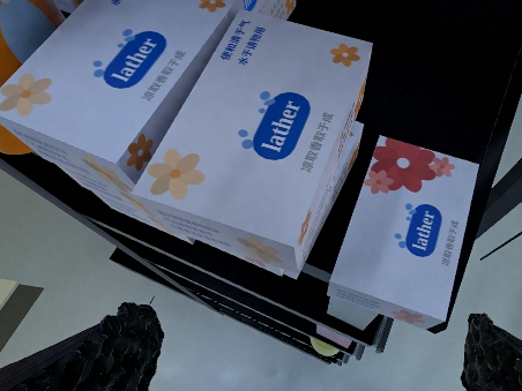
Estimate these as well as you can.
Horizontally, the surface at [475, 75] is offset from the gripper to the right.
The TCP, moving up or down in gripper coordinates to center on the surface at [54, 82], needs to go 5.4 cm up.
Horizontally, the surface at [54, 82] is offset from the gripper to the left.
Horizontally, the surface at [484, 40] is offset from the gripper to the right.
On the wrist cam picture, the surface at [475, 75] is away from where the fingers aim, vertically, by 4.2 cm up.
